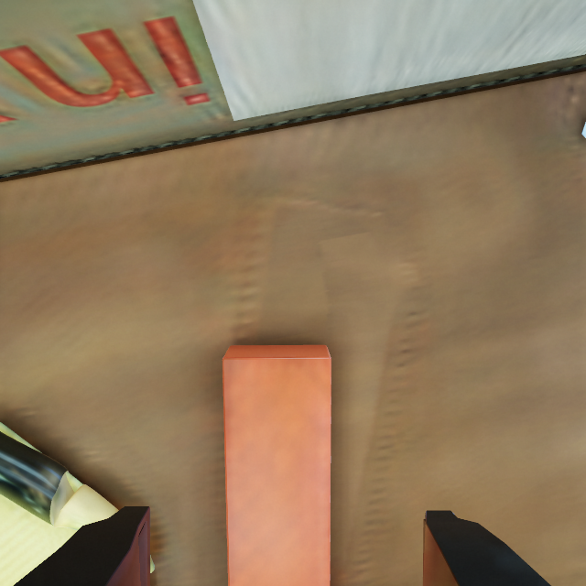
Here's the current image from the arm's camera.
> From where this photo was taken, how far away is pixel (252, 185)?
around 120 mm
> The orange block at pixel (285, 499) to pixel (366, 576), how far?
around 44 mm
> distance from camera to the orange block at pixel (285, 499)?
around 117 mm
> Find the distance between pixel (326, 152) and the camera.
around 119 mm
> Distance, pixel (395, 429) to pixel (67, 157)?
around 121 mm
> distance camera pixel (526, 364)
around 126 mm
> Does the gap between the lens and pixel (327, 25) exceed 36 mm? Yes or no?
yes
